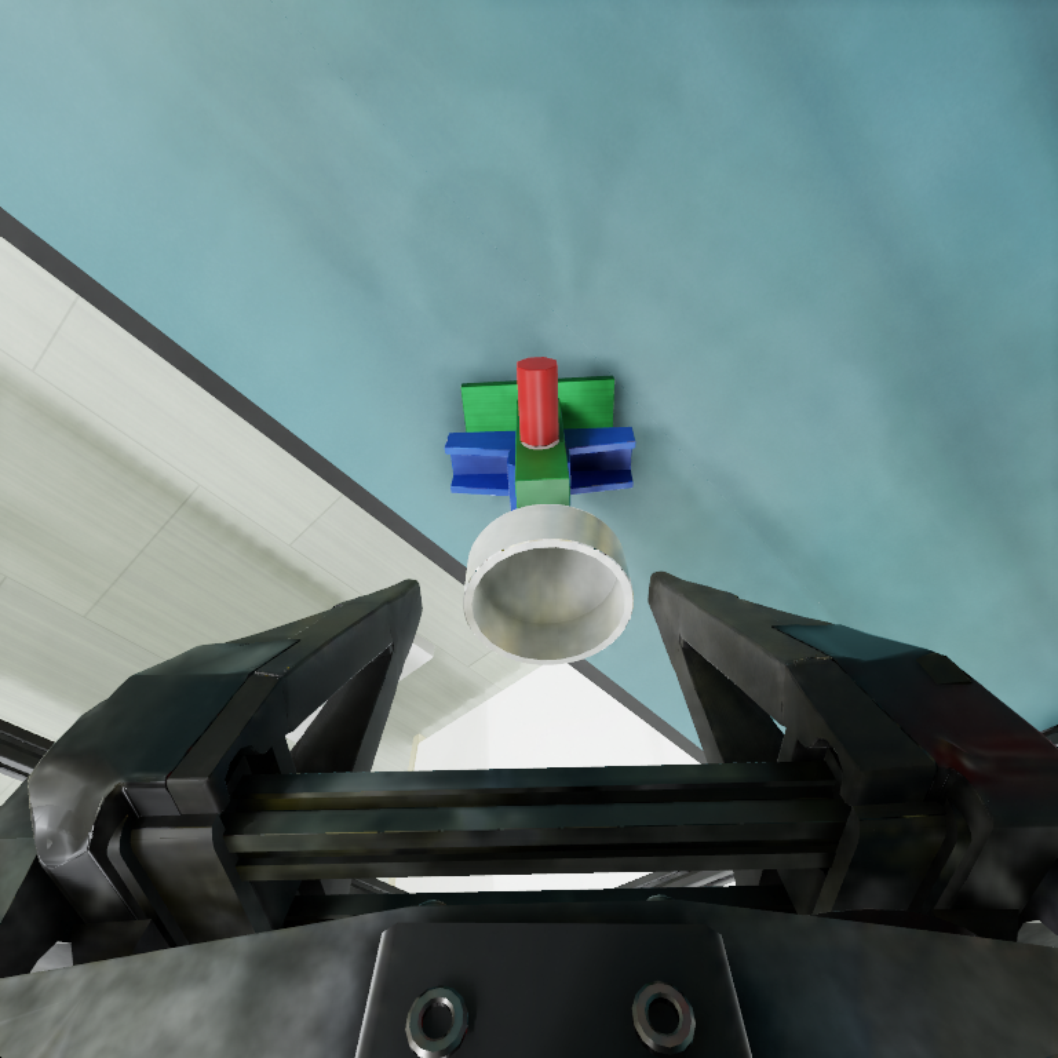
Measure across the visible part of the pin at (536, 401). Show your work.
True size ~ 1.3 cm
Opposite edges: (518, 402), (557, 401)
Size in pixels = sqrt((557 - 518)**2 + (402 - 401)**2) = 39 px
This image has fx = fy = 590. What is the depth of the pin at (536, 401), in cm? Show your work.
Depth = focal length * true size / size in pixels = 590 * 1.3 / 39 = 19.7 cm
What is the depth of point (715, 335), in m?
0.223
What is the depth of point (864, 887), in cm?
8.1
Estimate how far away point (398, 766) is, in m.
1.648
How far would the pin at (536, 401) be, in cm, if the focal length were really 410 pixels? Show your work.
Depth = focal length * true size / size in pixels = 410 * 1.3 / 39 = 13.7 cm
